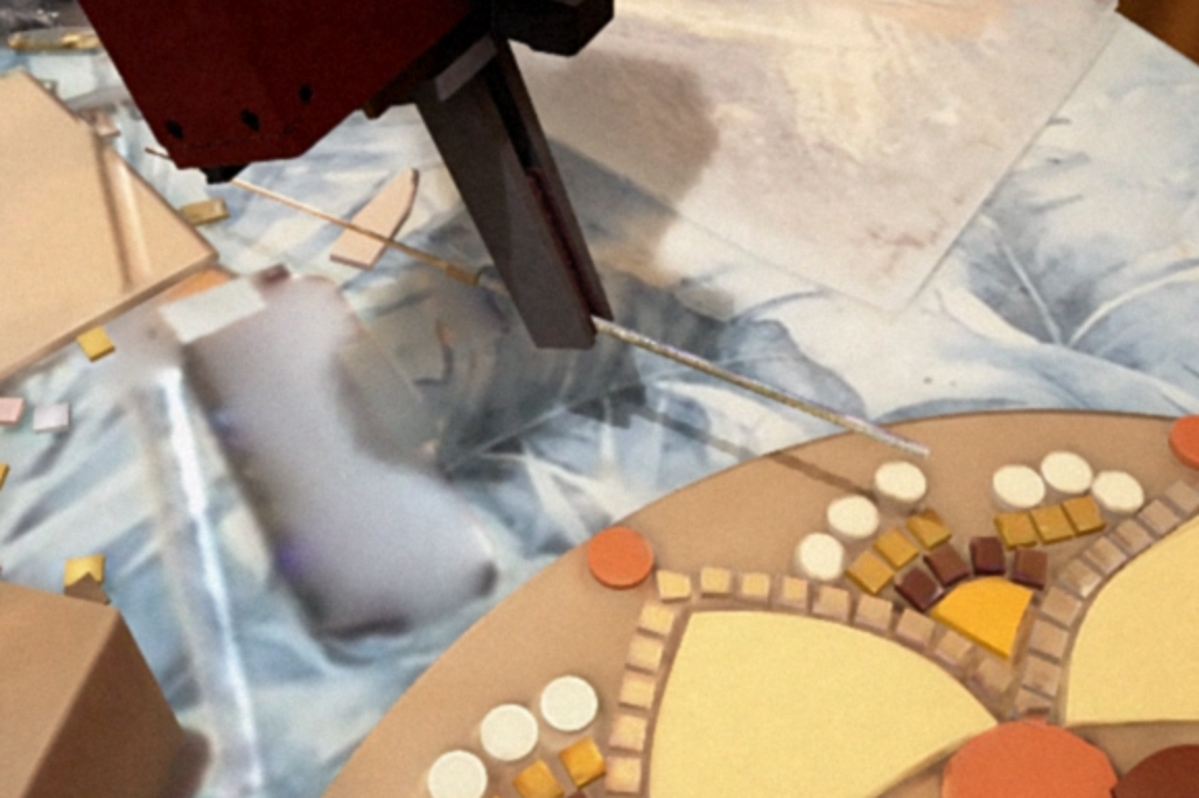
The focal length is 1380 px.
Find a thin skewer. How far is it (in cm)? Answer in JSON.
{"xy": [629, 338], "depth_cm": 39.8}
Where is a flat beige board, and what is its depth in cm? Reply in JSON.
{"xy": [19, 204], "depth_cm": 49.5}
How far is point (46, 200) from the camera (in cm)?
49.6
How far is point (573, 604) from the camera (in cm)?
38.8
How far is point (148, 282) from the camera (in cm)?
47.0
